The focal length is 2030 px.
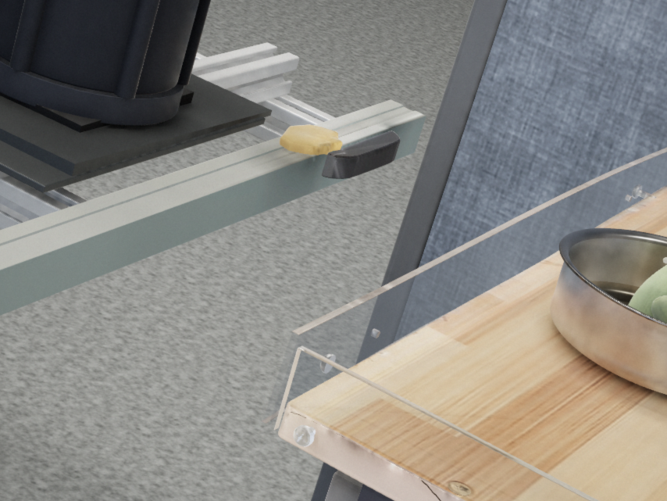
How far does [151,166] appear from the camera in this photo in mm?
2473

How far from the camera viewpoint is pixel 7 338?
1.964 metres

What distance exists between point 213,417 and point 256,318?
247mm

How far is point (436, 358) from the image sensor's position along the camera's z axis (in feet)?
2.384

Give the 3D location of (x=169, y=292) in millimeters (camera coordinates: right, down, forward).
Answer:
(-174, 45, 2162)

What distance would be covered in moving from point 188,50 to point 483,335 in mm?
183

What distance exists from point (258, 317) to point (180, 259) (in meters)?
0.135

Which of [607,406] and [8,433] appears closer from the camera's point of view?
[607,406]

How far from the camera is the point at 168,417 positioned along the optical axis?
1.910 metres

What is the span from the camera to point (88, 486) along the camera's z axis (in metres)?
1.758

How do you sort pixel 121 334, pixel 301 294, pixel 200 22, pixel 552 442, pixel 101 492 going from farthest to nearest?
pixel 301 294 > pixel 121 334 > pixel 101 492 > pixel 200 22 > pixel 552 442

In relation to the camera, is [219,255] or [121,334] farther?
[219,255]

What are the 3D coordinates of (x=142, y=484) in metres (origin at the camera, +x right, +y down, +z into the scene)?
(-0.168, 0.205, 1.787)

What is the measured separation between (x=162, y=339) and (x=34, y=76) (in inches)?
49.75

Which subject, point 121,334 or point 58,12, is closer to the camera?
point 58,12

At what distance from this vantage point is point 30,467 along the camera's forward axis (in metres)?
1.759

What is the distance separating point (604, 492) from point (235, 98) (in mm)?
302

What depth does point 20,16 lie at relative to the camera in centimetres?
80.3

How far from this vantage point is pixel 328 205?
99.46 inches

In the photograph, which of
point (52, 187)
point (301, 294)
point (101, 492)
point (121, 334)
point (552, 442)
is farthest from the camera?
point (301, 294)

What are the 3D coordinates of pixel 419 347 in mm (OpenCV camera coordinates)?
(31, 35, 731)

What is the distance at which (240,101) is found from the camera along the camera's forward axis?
2.943ft

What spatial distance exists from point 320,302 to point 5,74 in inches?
57.23
